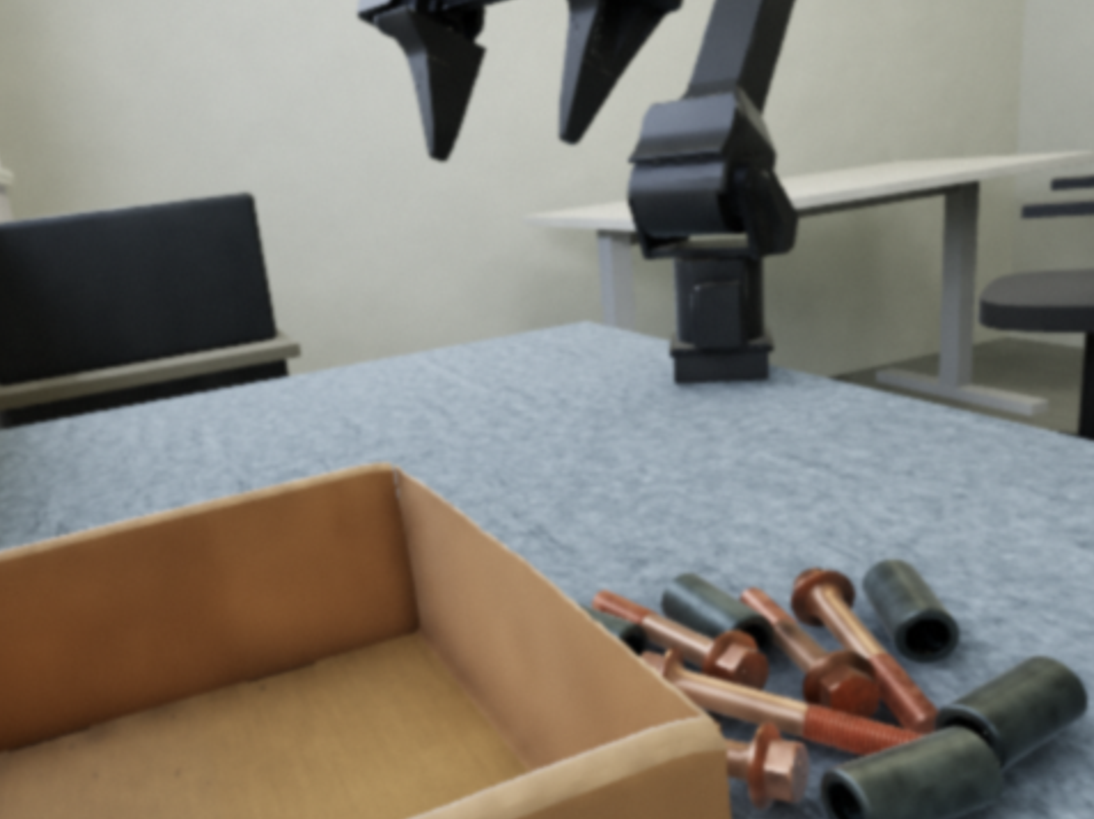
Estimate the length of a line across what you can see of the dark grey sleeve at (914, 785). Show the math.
Real size ≈ 3.9 cm
Edge pixels: (828, 816), (995, 758)
Apparent size = √((995 − 828)² + (816 − 758)²) = 177 px
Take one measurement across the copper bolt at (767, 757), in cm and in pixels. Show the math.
Real size ≈ 1.9 cm
Edge pixels: (765, 723), (770, 804)
Apparent size = √((770 − 765)² + (804 − 723)²) = 81 px
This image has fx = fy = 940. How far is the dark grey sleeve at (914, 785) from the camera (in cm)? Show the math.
Depth = focal length × real size ÷ apparent size = 940 × 3.9 ÷ 177 = 20.7 cm
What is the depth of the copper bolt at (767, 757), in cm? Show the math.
Depth = focal length × real size ÷ apparent size = 940 × 1.9 ÷ 81 = 22.0 cm
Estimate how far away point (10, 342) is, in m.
1.309
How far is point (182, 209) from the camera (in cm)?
134.6
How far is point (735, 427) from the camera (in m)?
0.521
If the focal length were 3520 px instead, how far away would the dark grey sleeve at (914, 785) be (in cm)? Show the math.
Depth = focal length × real size ÷ apparent size = 3520 × 3.9 ÷ 177 = 77.6 cm
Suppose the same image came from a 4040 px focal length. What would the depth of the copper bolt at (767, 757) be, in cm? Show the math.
Depth = focal length × real size ÷ apparent size = 4040 × 1.9 ÷ 81 = 94.8 cm
